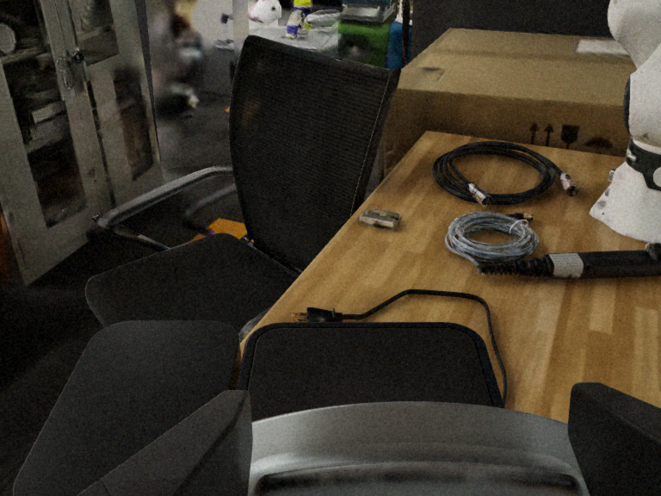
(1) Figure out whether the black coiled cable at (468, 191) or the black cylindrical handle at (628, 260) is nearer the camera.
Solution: The black cylindrical handle is in front.
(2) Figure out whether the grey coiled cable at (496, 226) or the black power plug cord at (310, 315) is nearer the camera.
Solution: The black power plug cord is in front.
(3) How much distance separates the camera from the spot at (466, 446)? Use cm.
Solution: Maybe 11.0 cm.
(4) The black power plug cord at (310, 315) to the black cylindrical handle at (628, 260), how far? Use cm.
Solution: Looks like 46.6 cm.
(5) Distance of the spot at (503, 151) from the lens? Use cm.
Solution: It's 131.1 cm away.
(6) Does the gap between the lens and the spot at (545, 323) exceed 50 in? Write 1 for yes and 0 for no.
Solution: 0
